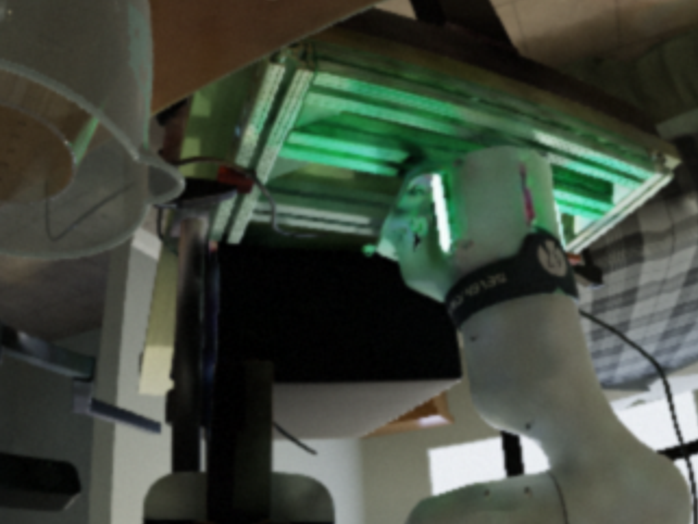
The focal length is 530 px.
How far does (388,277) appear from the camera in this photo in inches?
28.60

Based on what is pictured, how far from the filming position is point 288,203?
55.5cm

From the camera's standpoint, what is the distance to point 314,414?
2.581 feet

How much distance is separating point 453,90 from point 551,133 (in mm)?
113

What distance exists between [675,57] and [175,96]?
1.59m

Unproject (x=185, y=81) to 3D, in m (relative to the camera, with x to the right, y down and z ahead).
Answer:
(-0.098, -0.112, 0.301)

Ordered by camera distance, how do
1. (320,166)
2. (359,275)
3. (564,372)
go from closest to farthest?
(564,372)
(320,166)
(359,275)

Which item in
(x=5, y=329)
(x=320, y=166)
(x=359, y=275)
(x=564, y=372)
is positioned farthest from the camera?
(x=359, y=275)

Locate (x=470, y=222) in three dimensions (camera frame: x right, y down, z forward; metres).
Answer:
(0.108, -0.034, 0.459)

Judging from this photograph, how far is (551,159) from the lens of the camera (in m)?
0.52

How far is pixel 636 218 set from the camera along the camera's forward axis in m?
1.15

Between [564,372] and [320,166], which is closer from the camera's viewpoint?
[564,372]

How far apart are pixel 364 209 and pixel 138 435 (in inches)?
59.91

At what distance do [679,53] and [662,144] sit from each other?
3.449 ft

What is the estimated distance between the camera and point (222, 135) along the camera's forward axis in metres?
0.50

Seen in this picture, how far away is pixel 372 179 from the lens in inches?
23.29

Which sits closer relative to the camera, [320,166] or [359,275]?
[320,166]

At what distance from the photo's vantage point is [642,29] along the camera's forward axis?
134.1 centimetres

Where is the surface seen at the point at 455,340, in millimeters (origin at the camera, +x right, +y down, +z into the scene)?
(147, 106, 713)

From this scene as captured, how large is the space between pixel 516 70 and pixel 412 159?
164mm

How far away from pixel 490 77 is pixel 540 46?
110.5 centimetres

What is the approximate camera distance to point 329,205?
1.889 feet
